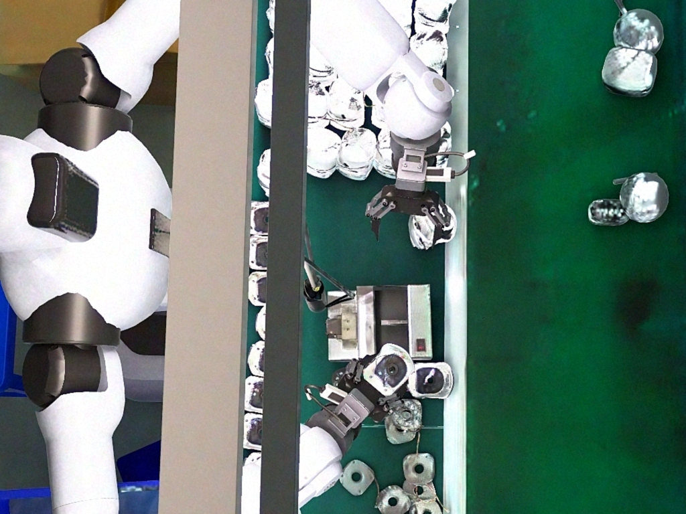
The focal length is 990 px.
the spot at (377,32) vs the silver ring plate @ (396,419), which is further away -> silver ring plate @ (396,419)
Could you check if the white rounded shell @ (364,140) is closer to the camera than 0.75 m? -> No.
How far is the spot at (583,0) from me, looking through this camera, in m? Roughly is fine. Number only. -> 2.0
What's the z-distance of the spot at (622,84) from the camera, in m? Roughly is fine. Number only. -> 1.9
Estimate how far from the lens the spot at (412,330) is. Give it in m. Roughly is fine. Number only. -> 1.7
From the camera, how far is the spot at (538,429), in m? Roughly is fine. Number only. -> 1.8
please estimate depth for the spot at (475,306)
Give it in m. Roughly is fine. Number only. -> 1.9
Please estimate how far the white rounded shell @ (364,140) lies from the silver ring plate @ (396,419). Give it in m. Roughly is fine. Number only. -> 0.5
